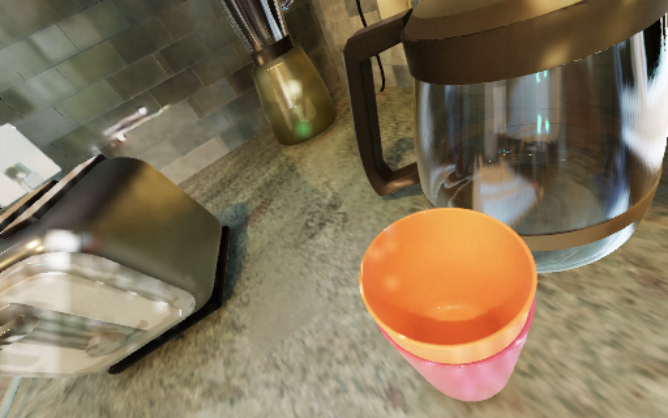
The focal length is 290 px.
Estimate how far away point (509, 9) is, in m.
0.12
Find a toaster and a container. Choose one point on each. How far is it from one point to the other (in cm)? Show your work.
Toaster: at (85, 308), depth: about 21.2 cm
Container: at (296, 106), depth: about 52.9 cm
Offset in the image plane: about 28.7 cm
Depth offset = 52.9 - 21.2 = 31.7 cm
Distance = sqrt(offset in the image plane^2 + depth offset^2) = sqrt(28.7^2 + 31.7^2) = 42.8 cm
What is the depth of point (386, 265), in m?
0.17
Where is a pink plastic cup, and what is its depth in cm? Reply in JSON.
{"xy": [444, 376], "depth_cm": 13.2}
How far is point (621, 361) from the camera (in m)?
0.16
